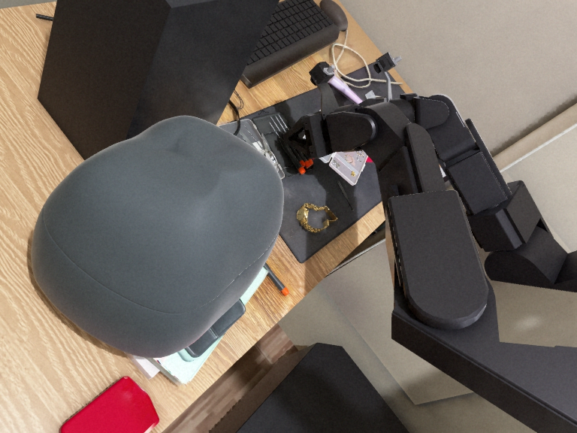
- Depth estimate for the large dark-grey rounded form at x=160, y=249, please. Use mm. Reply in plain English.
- It's about 407 millimetres away.
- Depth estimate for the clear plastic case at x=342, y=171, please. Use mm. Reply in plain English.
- It's about 909 millimetres away.
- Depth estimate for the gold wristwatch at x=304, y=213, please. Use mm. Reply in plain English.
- It's about 777 millimetres away.
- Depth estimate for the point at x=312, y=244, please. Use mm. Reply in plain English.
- It's about 787 millimetres away.
